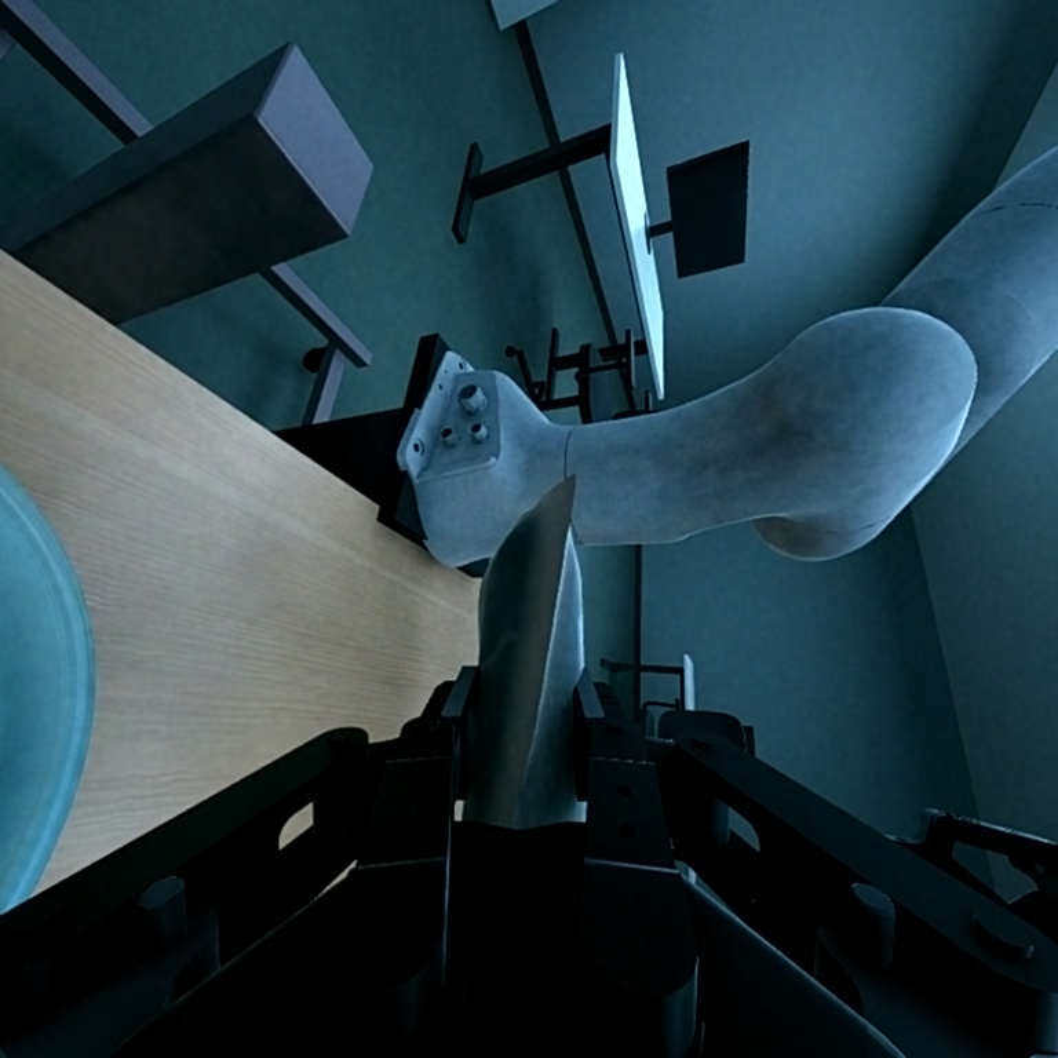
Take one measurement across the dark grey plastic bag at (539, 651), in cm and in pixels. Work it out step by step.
Physical size ≈ 3.3 cm
Endpoints: (479, 653), (582, 650)
Size in pixels = sqrt((582 - 479)^2 + (653 - 650)^2) = 103 px
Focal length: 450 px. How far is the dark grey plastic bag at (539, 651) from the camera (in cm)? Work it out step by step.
Distance = focal length * physical size / size in pixels = 450 * 3.3 / 103 = 14.4 cm
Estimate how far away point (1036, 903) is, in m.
0.243
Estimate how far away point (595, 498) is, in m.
0.359
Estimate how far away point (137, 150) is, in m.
0.337
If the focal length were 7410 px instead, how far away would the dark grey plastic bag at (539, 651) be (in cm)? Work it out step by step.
Distance = focal length * physical size / size in pixels = 7410 * 3.3 / 103 = 237.4 cm
